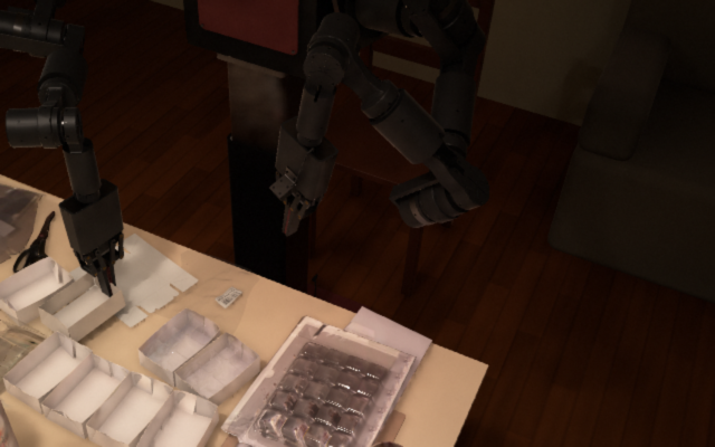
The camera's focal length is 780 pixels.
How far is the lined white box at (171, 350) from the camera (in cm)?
136.8
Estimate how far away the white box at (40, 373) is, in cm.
126.4
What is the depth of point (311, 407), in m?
1.289
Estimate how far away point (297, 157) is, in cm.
120.8
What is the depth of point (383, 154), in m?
2.379
